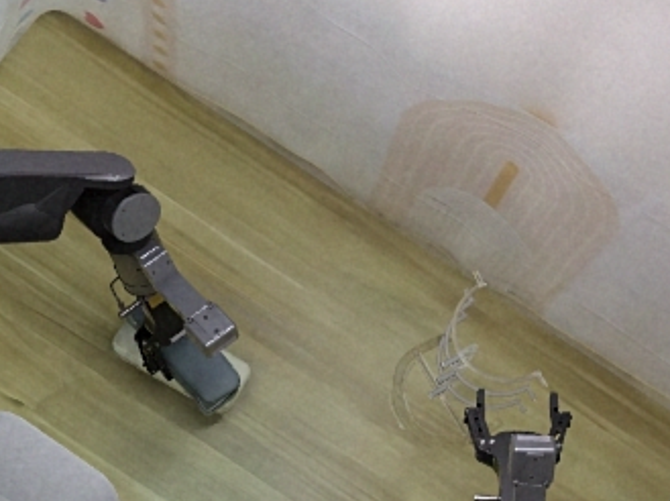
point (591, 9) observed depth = 1.35m.
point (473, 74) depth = 1.53m.
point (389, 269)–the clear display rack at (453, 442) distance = 0.24m.
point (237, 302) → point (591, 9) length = 0.76m.
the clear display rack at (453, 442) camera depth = 1.92m.
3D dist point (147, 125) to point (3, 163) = 0.44m.
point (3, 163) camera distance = 1.61m.
